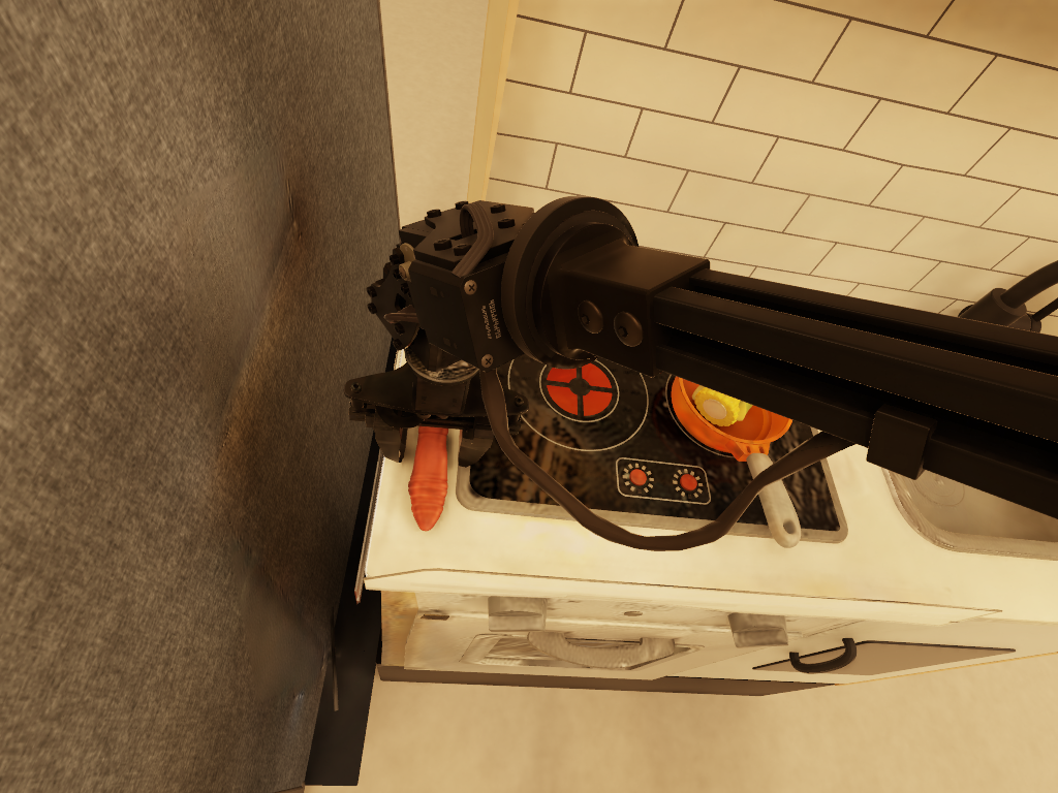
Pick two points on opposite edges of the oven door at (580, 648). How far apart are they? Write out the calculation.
True span ≈ 32.4 cm
Opposite edges: (407, 638), (732, 657)
Apparent span = sqrt((732 - 407)^2 + (657 - 638)^2) = 326 px
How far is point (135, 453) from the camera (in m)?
0.333
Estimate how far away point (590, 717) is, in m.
0.912
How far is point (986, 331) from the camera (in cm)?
9.2
